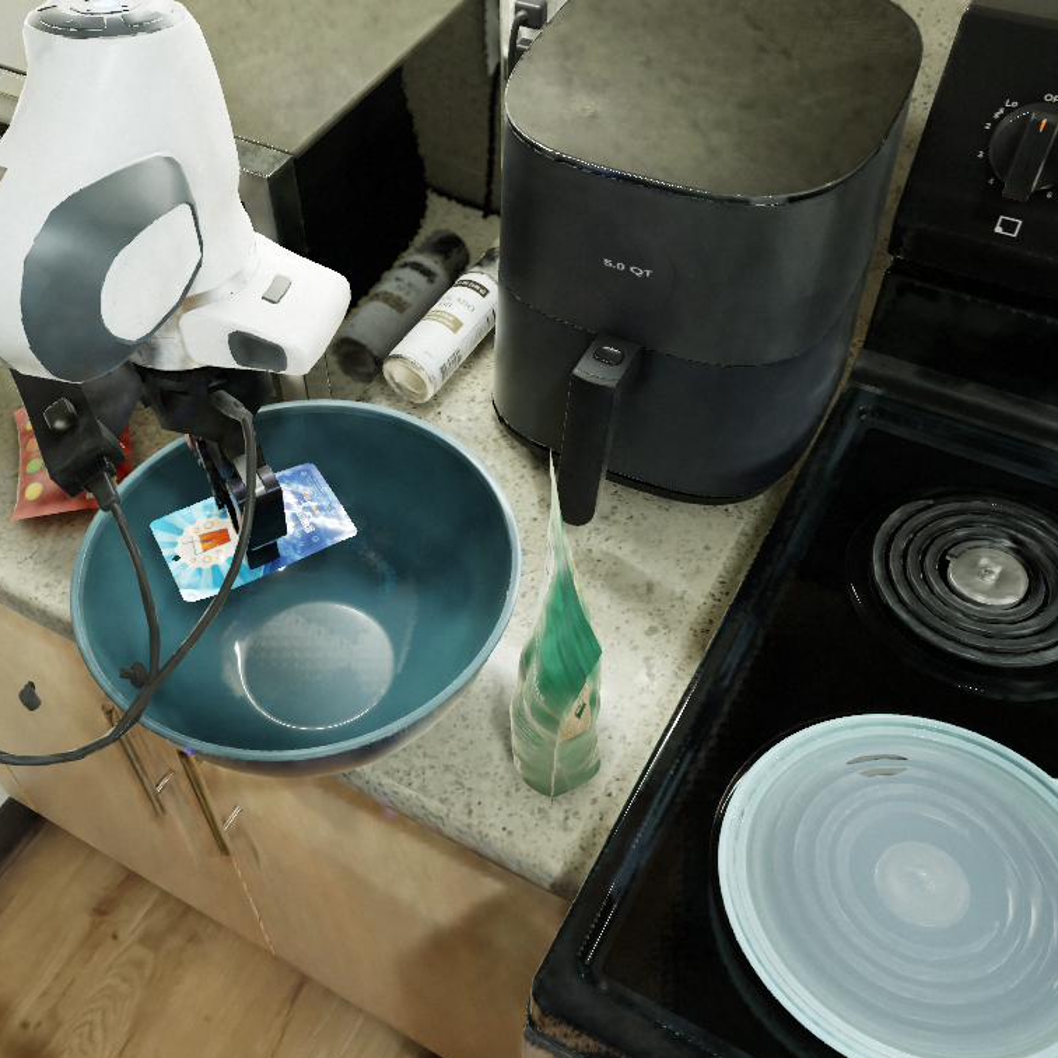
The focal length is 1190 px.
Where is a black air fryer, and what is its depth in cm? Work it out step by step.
Position in the image: (634, 248)
Opposite edges: (499, 253), (870, 269)
Size in pixels = √((870 − 499)² + (269 − 253)²) = 371 px
True size ≈ 26.1 cm
Depth = focal length × true size ÷ size in pixels = 1190 × 26.1 ÷ 371 = 83.7 cm
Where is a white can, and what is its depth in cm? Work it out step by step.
Position in the image: (452, 321)
Opposite edges: (432, 306), (476, 345)
Size in pixels = √((476 − 432)² + (345 − 306)²) = 59 px
True size ≈ 5.2 cm
Depth = focal length × true size ÷ size in pixels = 1190 × 5.2 ÷ 59 = 104.9 cm
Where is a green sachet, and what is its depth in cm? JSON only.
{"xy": [545, 683], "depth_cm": 69.5}
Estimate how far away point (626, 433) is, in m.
0.907
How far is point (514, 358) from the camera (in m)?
0.930
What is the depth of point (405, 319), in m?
1.039
